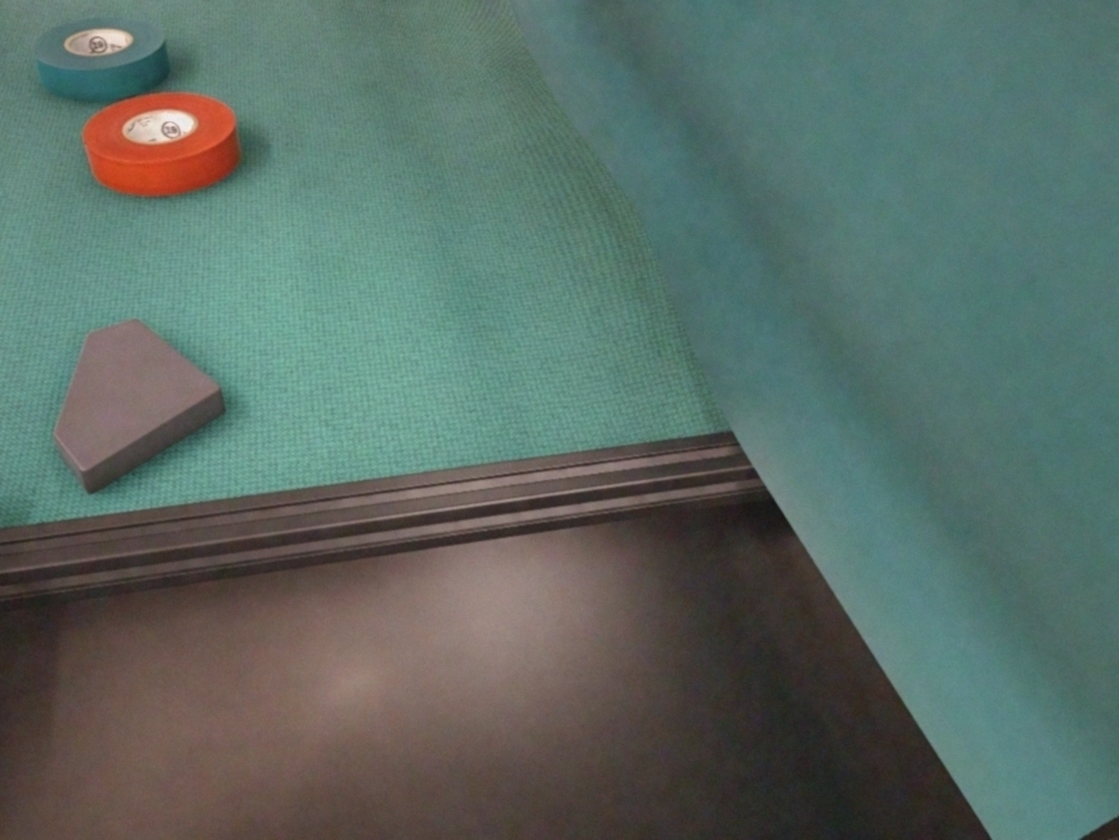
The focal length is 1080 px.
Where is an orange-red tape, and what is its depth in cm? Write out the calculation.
Position in the image: (160, 161)
Opposite edges: (88, 157), (237, 131)
Size in the image = sqrt((237 - 88)^2 + (157 - 131)^2) = 151 px
True size ≈ 7.2 cm
Depth = focal length * true size / size in the image = 1080 * 7.2 / 151 = 51.5 cm
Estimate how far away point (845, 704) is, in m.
0.335
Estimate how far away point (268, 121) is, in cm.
59.6
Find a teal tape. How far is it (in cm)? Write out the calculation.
Position in the image: (68, 61)
Opposite edges: (38, 71), (167, 45)
Size in the image = sqrt((167 - 38)^2 + (71 - 45)^2) = 132 px
True size ≈ 7.1 cm
Depth = focal length * true size / size in the image = 1080 * 7.1 / 132 = 58.1 cm
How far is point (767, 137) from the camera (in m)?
0.423
